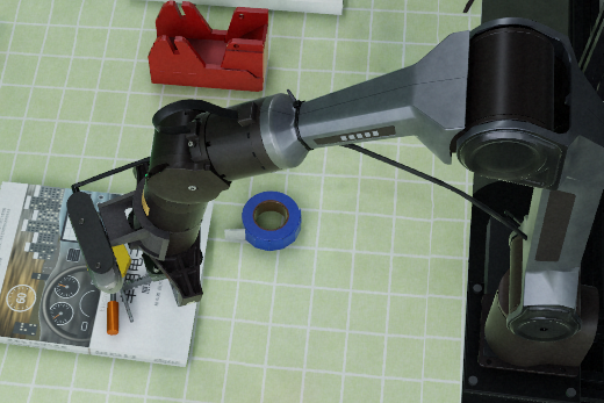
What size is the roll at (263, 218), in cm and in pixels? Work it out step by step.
Physical span: about 6.5 cm
Endpoints: (241, 213), (300, 228)
Span in the image = sqrt((300 - 241)^2 + (228 - 213)^2) = 61 px
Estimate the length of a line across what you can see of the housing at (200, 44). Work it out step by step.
Physical span: about 12.7 cm
Endpoints: (154, 41), (268, 50)
Span in the image = sqrt((268 - 154)^2 + (50 - 41)^2) = 114 px
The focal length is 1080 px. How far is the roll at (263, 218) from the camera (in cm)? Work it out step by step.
Distance from the camera = focal length * physical span / span in the image = 1080 * 6.5 / 61 = 115.1 cm
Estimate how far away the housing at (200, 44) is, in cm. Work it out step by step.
Distance from the camera = focal length * physical span / span in the image = 1080 * 12.7 / 114 = 120.3 cm
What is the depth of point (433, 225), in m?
1.154
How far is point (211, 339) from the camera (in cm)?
111.6
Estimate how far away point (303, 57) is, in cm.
127.0
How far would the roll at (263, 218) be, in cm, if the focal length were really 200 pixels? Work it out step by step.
Distance from the camera = focal length * physical span / span in the image = 200 * 6.5 / 61 = 21.3 cm
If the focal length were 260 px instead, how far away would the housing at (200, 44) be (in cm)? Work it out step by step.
Distance from the camera = focal length * physical span / span in the image = 260 * 12.7 / 114 = 29.0 cm
